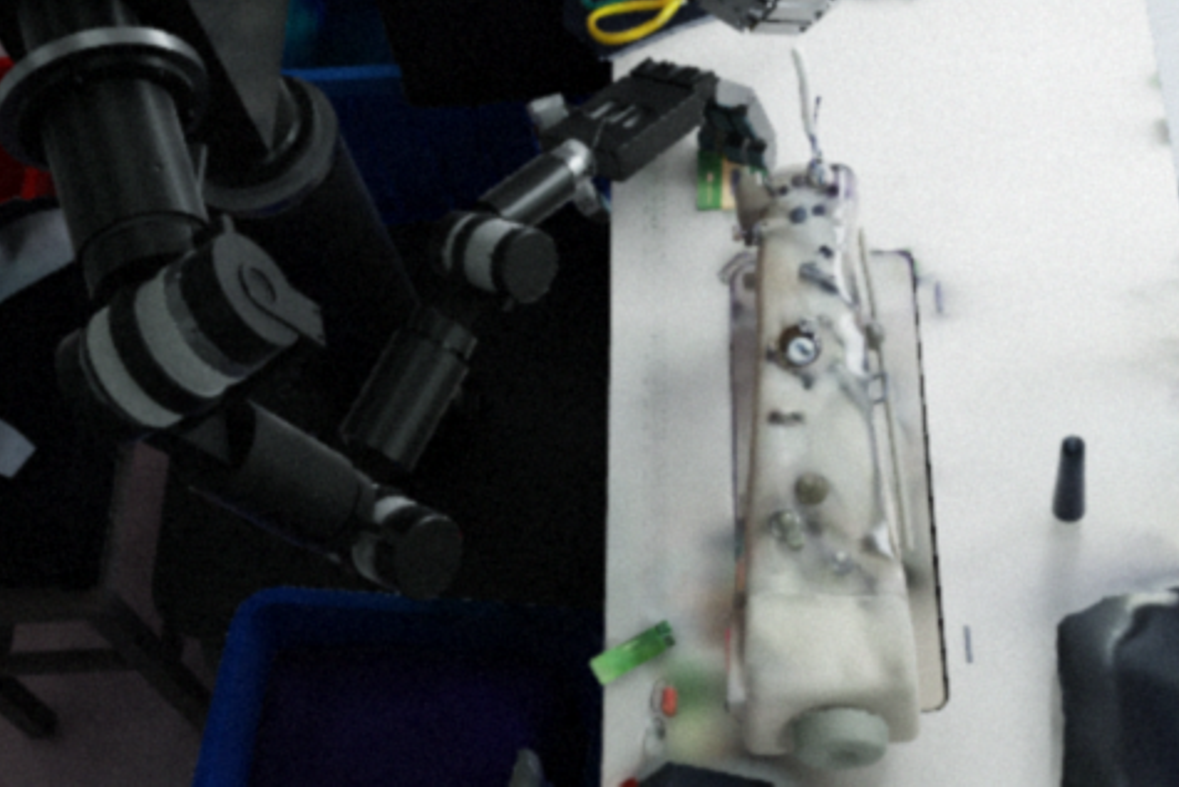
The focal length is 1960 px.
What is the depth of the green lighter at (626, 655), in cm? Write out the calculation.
Physical span ≈ 7.9 cm
Endpoints: (596, 673), (672, 630)
Apparent span = sqrt((672 - 596)^2 + (673 - 630)^2) = 87 px
Depth = focal length * physical span / apparent span = 1960 * 7.9 / 87 = 178.0 cm
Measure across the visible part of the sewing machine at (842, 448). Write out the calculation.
Physical span ≈ 17.8 cm
Endpoints: (732, 457), (922, 442)
Apparent span = sqrt((922 - 732)^2 + (457 - 442)^2) = 191 px
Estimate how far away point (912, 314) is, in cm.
191.2
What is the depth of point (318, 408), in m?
2.429
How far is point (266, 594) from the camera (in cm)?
204.0
